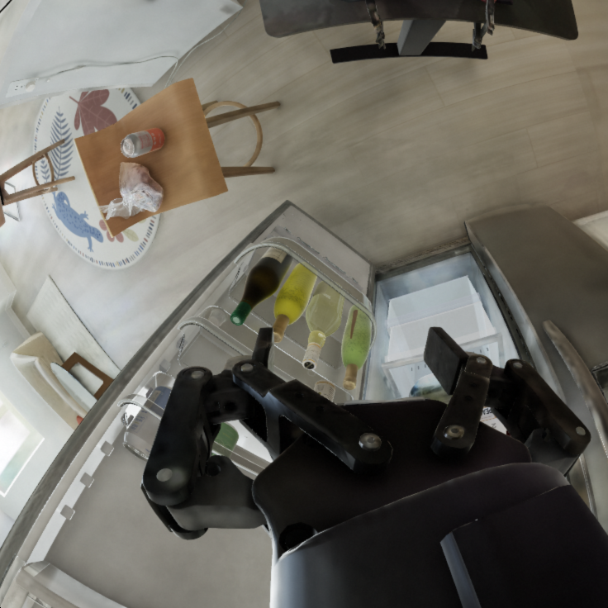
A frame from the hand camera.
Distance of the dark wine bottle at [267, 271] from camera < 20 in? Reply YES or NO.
NO
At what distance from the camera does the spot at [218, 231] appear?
The spot at [218, 231] sits about 151.3 cm away.
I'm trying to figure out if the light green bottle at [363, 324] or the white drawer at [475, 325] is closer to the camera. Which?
the light green bottle
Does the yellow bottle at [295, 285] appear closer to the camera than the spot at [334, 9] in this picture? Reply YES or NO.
NO
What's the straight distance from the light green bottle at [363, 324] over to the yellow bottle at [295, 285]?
I get 19.2 cm.
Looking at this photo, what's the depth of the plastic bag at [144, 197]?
62.4 cm from the camera.
